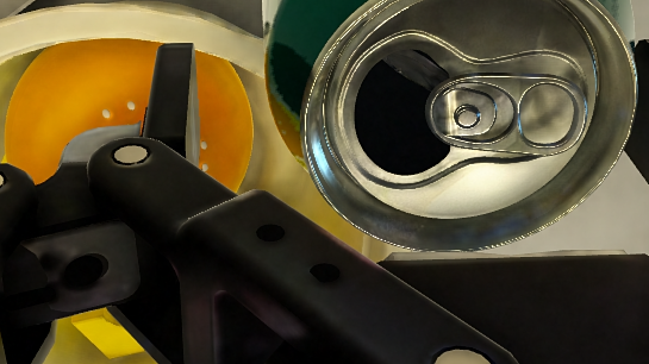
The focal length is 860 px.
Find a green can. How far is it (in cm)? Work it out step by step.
Position in the image: (490, 33)
Edge pixels: (263, 22), (632, 6)
Span in the image = √((632 - 263)² + (22 - 6)²) = 369 px
Real span ≈ 6.0 cm
Distance = focal length · real span / span in the image = 860 · 6.0 / 369 = 14.0 cm
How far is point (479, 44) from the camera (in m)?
0.133
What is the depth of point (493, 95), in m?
0.138
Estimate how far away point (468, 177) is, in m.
0.147
